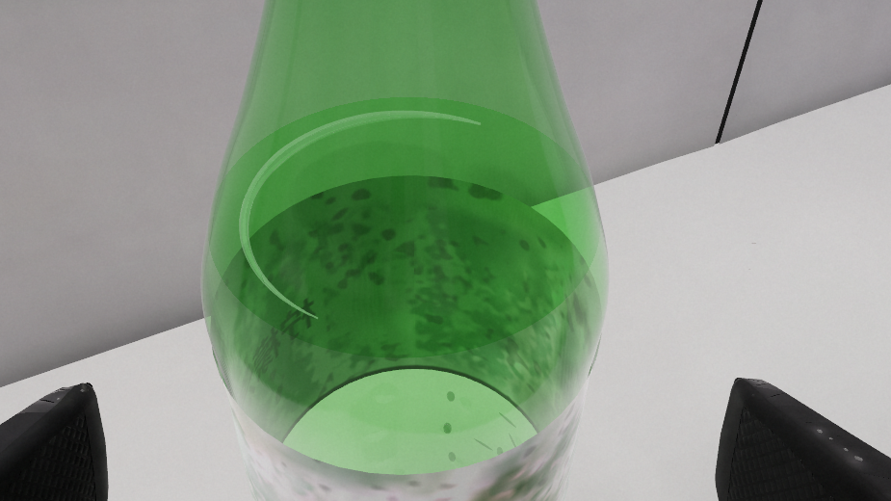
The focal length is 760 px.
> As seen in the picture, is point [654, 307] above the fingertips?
Yes.
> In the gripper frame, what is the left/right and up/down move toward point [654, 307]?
Right by 103 mm; down by 79 mm.
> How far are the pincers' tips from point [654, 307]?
~231 mm.
